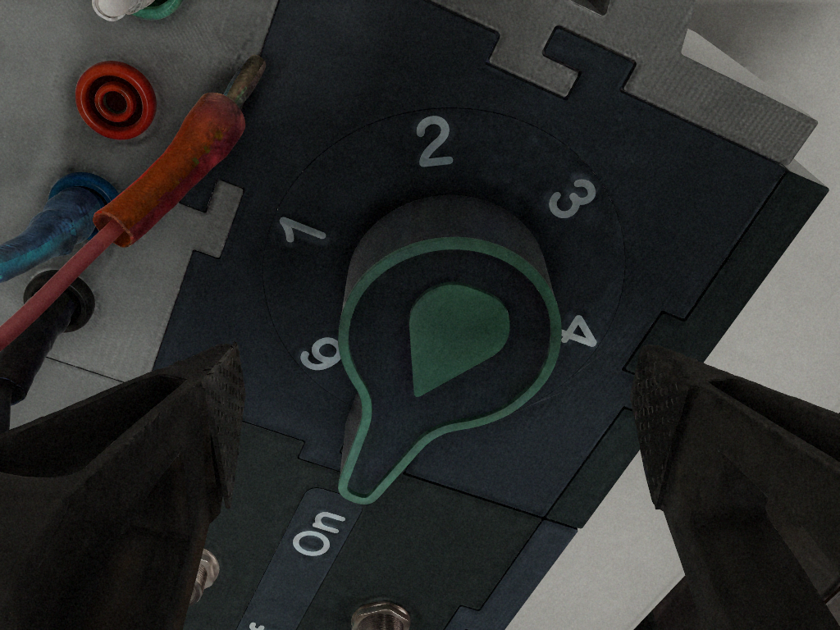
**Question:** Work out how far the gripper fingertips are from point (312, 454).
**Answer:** approx. 0.063 m

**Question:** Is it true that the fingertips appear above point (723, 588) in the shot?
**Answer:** yes

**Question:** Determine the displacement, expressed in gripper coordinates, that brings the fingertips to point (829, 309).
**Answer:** right: 0.135 m, then down: 0.054 m, then forward: 0.123 m

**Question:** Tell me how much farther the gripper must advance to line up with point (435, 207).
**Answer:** approx. 0.030 m

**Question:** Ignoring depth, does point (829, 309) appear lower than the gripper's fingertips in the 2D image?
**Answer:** no

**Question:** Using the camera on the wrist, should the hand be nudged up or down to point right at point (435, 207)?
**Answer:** up

